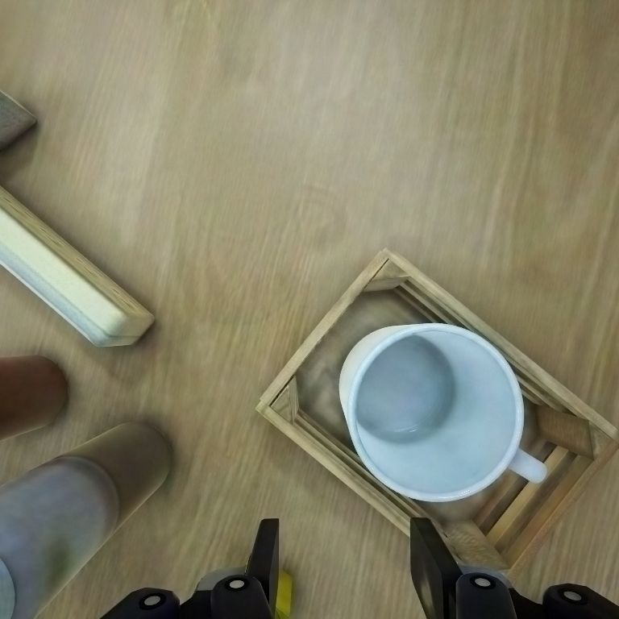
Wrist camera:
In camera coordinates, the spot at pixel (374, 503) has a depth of 8.6 in.
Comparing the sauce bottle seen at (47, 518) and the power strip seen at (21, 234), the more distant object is the power strip.
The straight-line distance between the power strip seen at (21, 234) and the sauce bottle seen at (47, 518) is 6.1 in.
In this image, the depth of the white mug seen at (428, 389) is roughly 10.6 in.
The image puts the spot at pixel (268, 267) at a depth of 11.2 in.
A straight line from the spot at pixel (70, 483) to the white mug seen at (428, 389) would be 7.8 in long.
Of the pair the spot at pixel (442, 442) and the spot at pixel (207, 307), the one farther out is the spot at pixel (207, 307).
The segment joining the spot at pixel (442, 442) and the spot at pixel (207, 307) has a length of 6.6 in.
